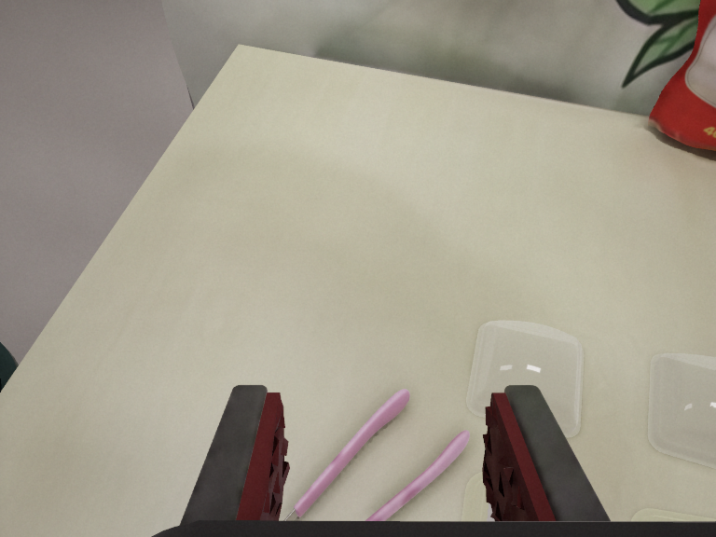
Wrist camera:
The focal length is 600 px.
hand-frame displacement to the point at (649,475): 17.0 cm to the right, then 19.2 cm down, then 20.7 cm forward
Euclidean distance to the point at (21,384) from fingertips: 37.8 cm
the point at (633,359) lateral displacement relative to the gripper: 18.2 cm to the right
gripper advance to level with the point at (633,359): 27.5 cm
